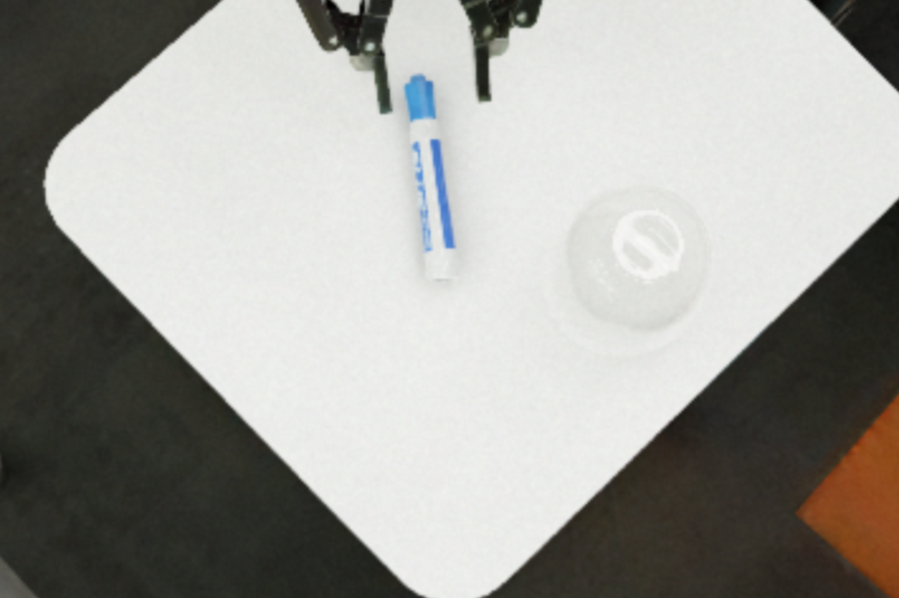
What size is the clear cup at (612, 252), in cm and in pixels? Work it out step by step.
Actual size ~ 8.3 cm
Edges: (570, 210), (686, 326)
Size in pixels = sqrt((686 - 570)**2 + (326 - 210)**2) = 164 px
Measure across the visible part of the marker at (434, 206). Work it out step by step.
Actual size ~ 9.4 cm
Edges: (424, 119), (443, 281)
Size in pixels = sqrt((443 - 424)**2 + (281 - 119)**2) = 163 px
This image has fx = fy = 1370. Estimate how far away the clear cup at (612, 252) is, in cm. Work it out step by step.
Distance from the camera = focal length * actual size / size in pixels = 1370 * 8.3 / 164 = 69.3 cm
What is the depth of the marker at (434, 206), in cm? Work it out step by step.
Distance from the camera = focal length * actual size / size in pixels = 1370 * 9.4 / 163 = 79.0 cm
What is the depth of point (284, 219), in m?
0.786
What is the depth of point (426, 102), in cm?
78.1
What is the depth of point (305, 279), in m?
0.779
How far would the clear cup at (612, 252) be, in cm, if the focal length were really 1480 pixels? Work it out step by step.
Distance from the camera = focal length * actual size / size in pixels = 1480 * 8.3 / 164 = 74.9 cm
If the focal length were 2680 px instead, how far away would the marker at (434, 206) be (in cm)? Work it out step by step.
Distance from the camera = focal length * actual size / size in pixels = 2680 * 9.4 / 163 = 154.6 cm
